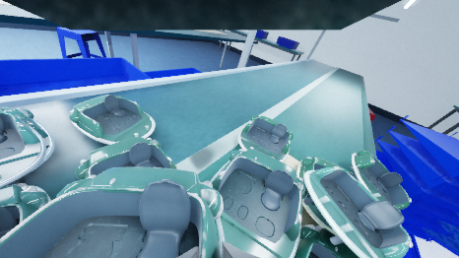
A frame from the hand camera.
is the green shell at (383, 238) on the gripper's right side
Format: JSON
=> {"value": true}
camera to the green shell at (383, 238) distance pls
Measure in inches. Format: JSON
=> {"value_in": 9.2}
